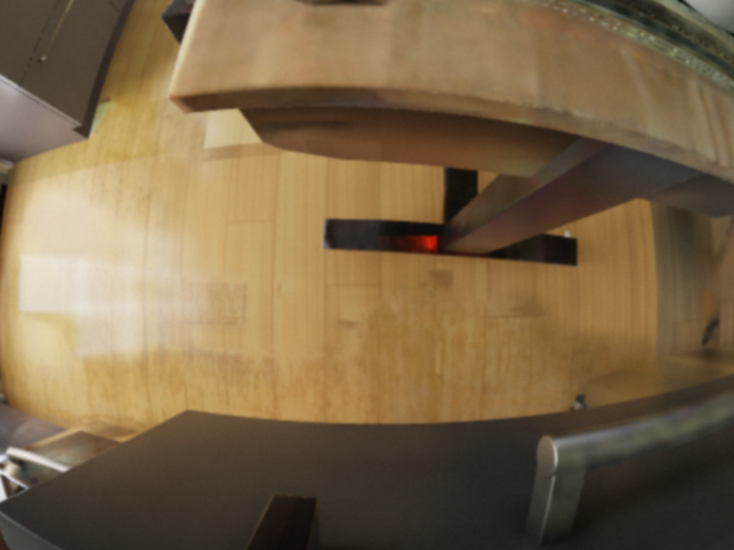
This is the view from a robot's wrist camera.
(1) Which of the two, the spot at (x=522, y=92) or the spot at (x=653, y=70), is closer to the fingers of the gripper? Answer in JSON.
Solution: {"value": "spot at (x=522, y=92)"}
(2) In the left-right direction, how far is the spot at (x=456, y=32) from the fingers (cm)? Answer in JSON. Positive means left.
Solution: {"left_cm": -6.4}
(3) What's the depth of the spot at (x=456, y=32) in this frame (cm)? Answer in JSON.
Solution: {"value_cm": 14.2}
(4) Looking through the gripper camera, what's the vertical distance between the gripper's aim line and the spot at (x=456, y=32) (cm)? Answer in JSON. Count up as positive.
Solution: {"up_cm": 19.1}
